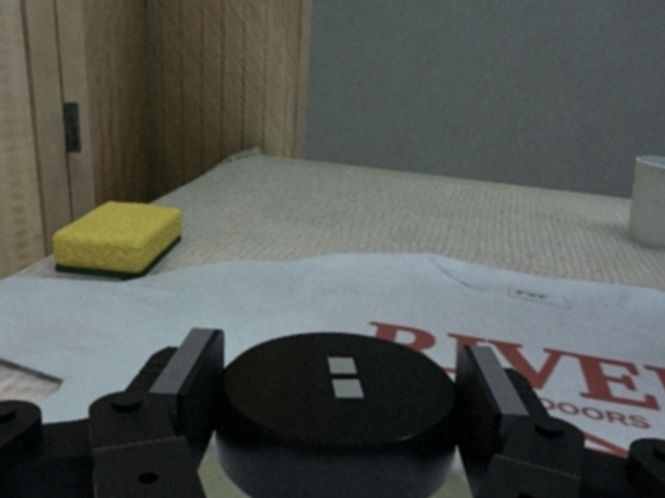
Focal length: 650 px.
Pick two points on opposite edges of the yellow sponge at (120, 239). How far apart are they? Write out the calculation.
True size ≈ 10.0 cm
Edges: (54, 233), (176, 245)
Size in pixels = sqrt((176 - 54)^2 + (245 - 233)^2) = 123 px
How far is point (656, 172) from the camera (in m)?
0.645
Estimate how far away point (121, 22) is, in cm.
63.9
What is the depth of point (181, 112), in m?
0.759
